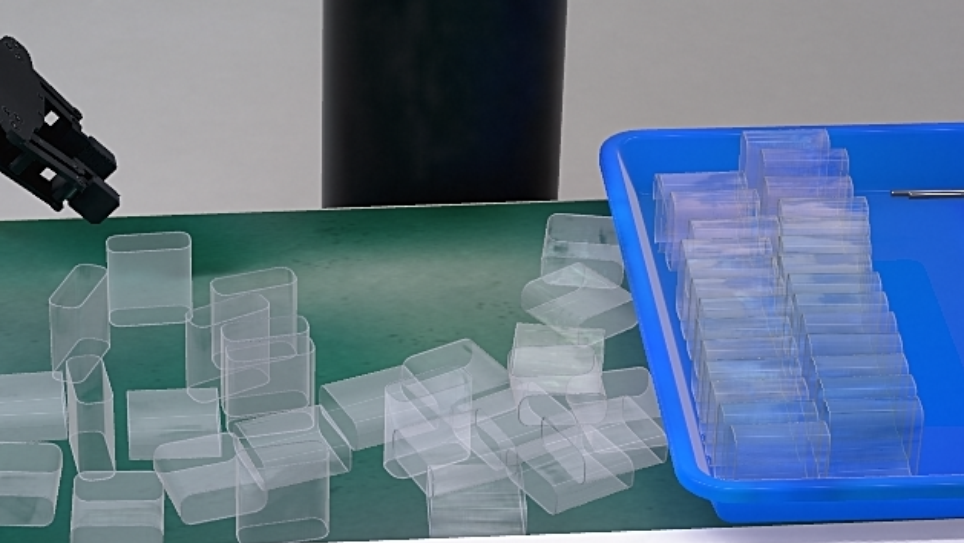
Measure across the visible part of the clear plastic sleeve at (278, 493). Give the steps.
Physical span ≈ 4.2 cm
Opposite edges: (236, 493), (329, 493)
Span in the image = 329 − 236 = 93 px
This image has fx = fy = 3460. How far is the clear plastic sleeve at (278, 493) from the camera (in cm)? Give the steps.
Depth = focal length × physical span / span in the image = 3460 × 4.2 / 93 = 156.3 cm
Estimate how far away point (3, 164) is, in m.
1.580
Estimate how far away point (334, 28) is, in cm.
181.8
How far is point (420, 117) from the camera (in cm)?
180.6
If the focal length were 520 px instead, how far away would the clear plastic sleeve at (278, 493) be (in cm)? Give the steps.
Depth = focal length × physical span / span in the image = 520 × 4.2 / 93 = 23.5 cm
